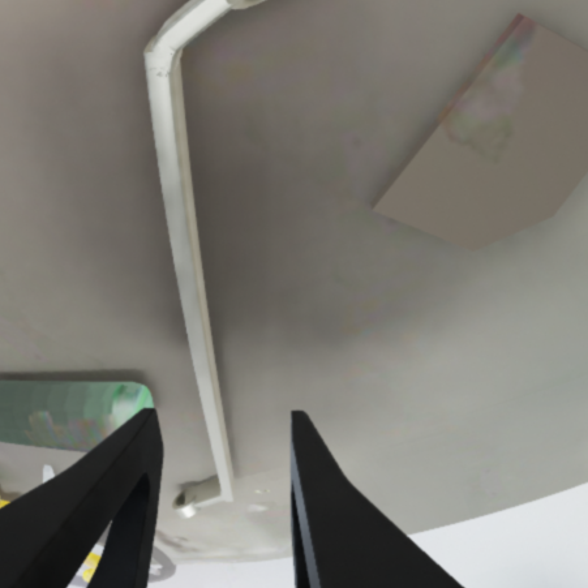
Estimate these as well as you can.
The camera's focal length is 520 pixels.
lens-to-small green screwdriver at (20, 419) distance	13.3cm
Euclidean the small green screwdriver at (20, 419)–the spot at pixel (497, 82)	14.6cm
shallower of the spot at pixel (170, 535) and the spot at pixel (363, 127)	The spot at pixel (363, 127)
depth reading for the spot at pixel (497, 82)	8.0cm
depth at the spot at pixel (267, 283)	11.7cm
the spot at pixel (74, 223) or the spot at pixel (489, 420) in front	The spot at pixel (74, 223)
